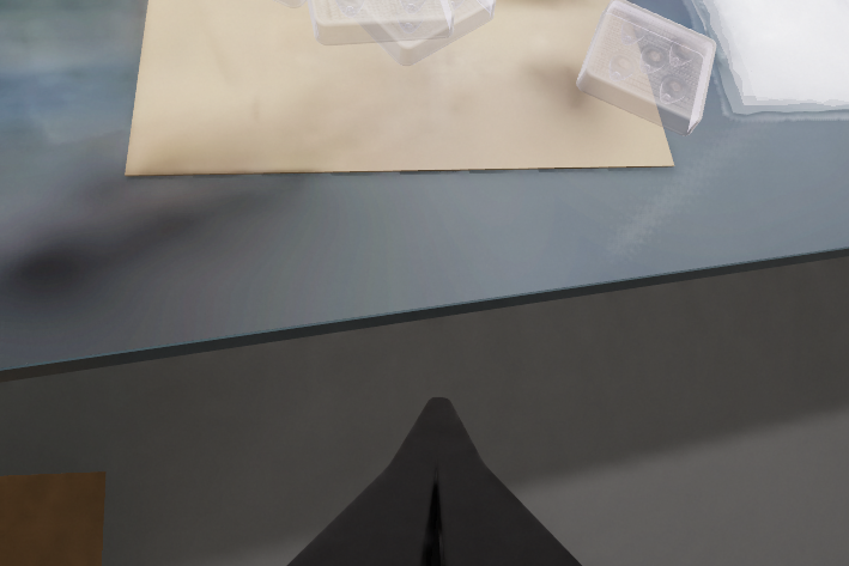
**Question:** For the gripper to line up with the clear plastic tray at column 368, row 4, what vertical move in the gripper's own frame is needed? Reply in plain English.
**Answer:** I'd say 4.2 inches up.

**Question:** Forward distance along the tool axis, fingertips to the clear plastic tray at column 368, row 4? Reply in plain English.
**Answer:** 11.9 inches more.

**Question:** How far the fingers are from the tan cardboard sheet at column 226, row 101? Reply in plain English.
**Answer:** Approximately 12.2 inches.

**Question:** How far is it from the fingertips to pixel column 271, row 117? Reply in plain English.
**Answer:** Something like 11.5 inches.

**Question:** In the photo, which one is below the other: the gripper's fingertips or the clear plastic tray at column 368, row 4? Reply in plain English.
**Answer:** The gripper's fingertips appear below the clear plastic tray at column 368, row 4 in the photo.

